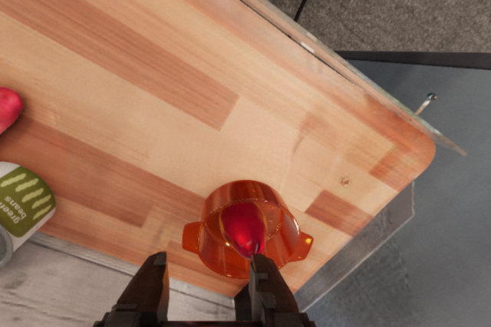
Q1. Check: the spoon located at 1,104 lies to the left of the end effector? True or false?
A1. true

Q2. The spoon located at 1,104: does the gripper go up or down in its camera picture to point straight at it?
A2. up

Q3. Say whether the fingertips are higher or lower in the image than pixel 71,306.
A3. higher

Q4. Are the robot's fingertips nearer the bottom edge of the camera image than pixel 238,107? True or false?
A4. true

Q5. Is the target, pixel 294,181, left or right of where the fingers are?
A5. right

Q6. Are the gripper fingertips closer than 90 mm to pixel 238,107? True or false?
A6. false

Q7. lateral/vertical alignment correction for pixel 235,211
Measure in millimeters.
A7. right: 19 mm / up: 5 mm

